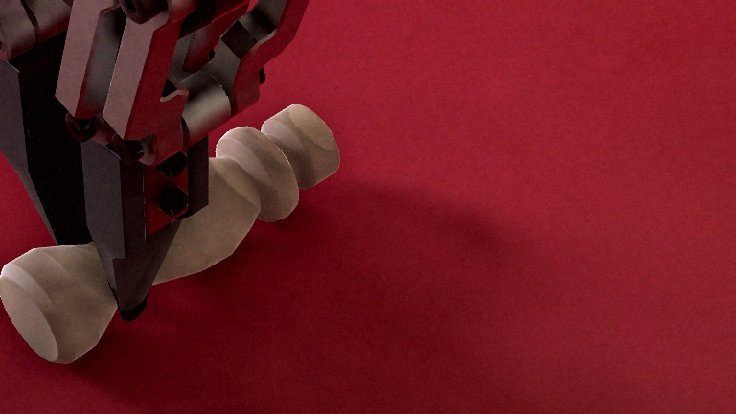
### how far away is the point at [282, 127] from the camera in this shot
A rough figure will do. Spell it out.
thirty-eight centimetres

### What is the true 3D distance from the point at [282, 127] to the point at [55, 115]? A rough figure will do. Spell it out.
six centimetres

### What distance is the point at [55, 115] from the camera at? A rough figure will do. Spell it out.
thirty-four centimetres

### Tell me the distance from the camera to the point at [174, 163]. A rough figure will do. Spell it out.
thirty-two centimetres

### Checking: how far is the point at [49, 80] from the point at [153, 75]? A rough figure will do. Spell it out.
six centimetres

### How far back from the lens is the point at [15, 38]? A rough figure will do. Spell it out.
thirty-two centimetres

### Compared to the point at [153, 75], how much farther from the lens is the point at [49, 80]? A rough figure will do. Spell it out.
six centimetres

